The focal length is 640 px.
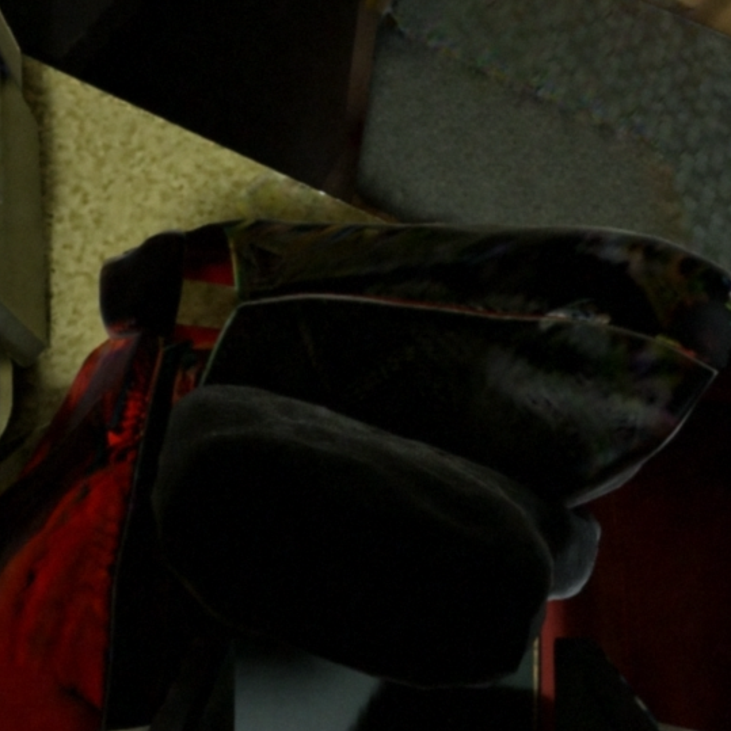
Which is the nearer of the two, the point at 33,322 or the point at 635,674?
the point at 635,674

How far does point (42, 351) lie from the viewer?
367 millimetres

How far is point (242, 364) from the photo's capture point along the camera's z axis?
0.256 m

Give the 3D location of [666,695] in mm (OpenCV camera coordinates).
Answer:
(115, 125, 251)

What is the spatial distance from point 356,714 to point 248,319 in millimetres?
206

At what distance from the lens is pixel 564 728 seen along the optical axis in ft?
0.405

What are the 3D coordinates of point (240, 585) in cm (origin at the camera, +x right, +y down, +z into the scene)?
(-1.9, 3.4, 10.1)

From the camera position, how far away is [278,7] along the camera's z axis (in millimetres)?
776

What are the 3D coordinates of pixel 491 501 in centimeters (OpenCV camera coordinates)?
(2.6, 2.8, 13.6)

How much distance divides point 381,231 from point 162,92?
46.7cm

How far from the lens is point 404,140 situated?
0.672 m

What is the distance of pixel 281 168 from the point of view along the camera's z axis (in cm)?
109.3

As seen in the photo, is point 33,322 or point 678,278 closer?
point 678,278

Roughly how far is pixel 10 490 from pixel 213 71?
56.3 cm

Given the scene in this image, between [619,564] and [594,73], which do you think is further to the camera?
[594,73]

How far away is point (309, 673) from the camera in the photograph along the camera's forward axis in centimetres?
32.8

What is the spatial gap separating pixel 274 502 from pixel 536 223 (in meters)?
0.607

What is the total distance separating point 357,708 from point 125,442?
0.177 m

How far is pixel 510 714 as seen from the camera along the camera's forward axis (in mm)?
334

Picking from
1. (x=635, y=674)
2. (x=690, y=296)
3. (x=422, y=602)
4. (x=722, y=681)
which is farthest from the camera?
(x=635, y=674)

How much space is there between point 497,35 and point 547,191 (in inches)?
8.22

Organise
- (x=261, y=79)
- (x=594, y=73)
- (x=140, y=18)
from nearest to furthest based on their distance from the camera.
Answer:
(x=140, y=18), (x=594, y=73), (x=261, y=79)

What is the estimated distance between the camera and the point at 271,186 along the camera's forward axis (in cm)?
41.7
